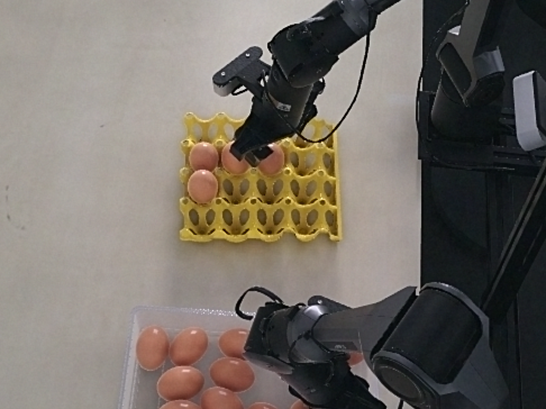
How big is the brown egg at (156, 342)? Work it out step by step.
Actual span ≈ 4.9 cm
Opposite edges: (138, 361), (166, 333)
Span in the image = √((166 − 138)² + (361 − 333)²) = 40 px
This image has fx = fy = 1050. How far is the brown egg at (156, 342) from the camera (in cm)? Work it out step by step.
Distance = focal length × actual span ÷ span in the image = 1050 × 4.9 ÷ 40 = 128.6 cm
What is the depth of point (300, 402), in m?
1.298
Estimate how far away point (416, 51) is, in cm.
169.9
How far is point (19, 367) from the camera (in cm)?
134.5
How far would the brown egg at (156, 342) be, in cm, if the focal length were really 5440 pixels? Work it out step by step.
Distance = focal length × actual span ÷ span in the image = 5440 × 4.9 ÷ 40 = 666.4 cm
